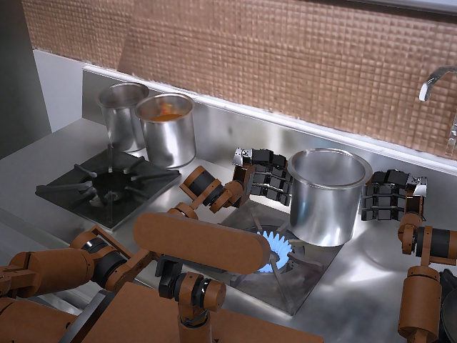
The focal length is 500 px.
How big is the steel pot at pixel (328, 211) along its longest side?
About 0.28 m.
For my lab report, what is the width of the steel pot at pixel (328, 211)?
About 0.19 m.
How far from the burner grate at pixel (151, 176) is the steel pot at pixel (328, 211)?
About 0.72 m.
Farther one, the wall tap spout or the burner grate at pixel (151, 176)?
The burner grate.
